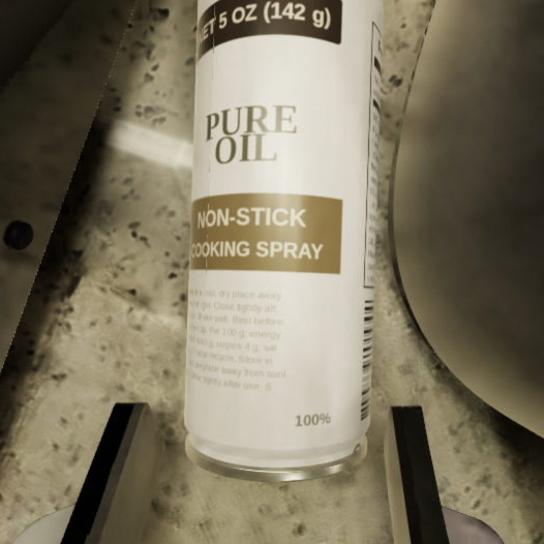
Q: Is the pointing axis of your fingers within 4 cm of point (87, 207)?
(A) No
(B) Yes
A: A
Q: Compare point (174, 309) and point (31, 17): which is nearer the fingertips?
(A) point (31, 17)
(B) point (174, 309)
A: B
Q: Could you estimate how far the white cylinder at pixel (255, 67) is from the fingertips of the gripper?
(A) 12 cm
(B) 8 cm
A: B
